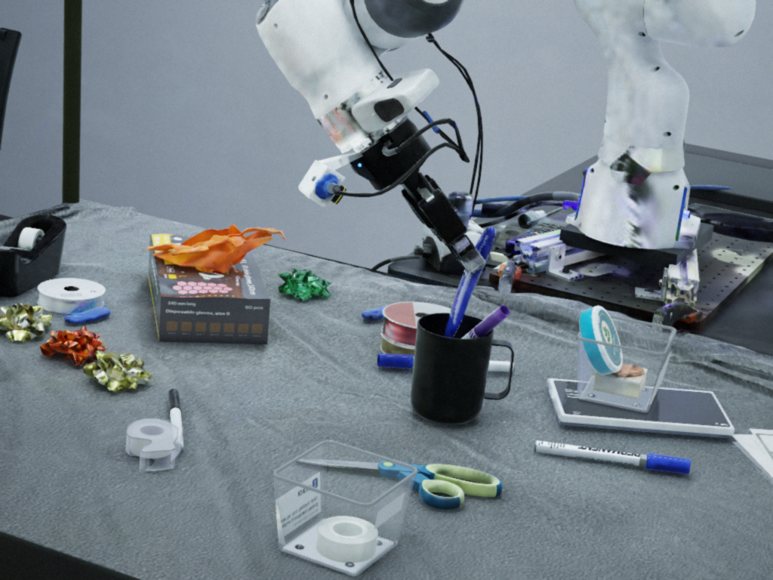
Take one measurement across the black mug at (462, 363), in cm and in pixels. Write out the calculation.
Real size ≈ 12.4 cm
Edge pixels: (457, 424), (467, 315)
Size in the image = sqrt((467 - 457)^2 + (424 - 315)^2) = 109 px
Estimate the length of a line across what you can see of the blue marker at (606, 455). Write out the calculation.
Real size ≈ 11.7 cm
Edge pixels: (534, 446), (646, 460)
Size in the image = sqrt((646 - 534)^2 + (460 - 446)^2) = 113 px
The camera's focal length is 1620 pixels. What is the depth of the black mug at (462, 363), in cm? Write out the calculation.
Distance from the camera = focal length * real size / size in the image = 1620 * 12.4 / 109 = 184.3 cm
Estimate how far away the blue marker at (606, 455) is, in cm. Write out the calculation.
Distance from the camera = focal length * real size / size in the image = 1620 * 11.7 / 113 = 167.7 cm
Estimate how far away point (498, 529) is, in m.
1.534
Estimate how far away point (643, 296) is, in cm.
221.1
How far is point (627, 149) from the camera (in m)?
2.214
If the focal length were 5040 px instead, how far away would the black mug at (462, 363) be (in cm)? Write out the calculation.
Distance from the camera = focal length * real size / size in the image = 5040 * 12.4 / 109 = 573.4 cm
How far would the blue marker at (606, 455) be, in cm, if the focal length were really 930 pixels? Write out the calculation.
Distance from the camera = focal length * real size / size in the image = 930 * 11.7 / 113 = 96.3 cm
